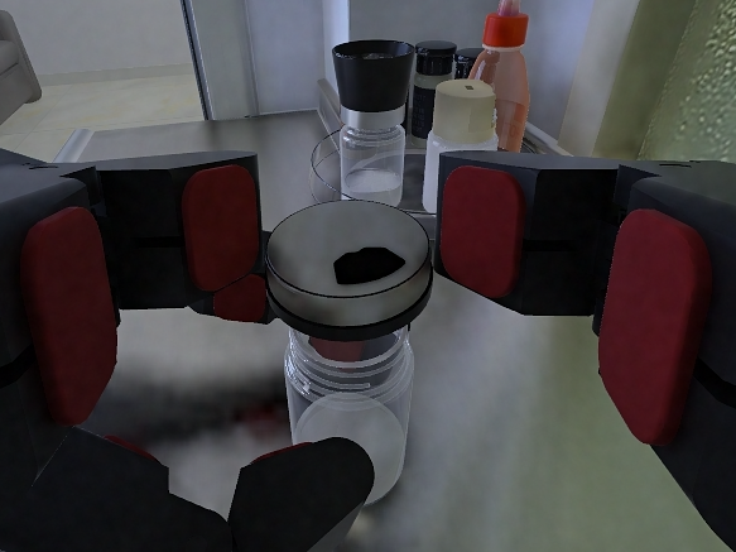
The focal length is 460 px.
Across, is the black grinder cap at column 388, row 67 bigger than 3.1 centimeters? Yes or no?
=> yes
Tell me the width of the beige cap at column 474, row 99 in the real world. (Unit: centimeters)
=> 4.2 centimeters
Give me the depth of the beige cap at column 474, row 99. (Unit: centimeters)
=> 31.9 centimeters
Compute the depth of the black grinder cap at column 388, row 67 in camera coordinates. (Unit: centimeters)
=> 31.8 centimeters
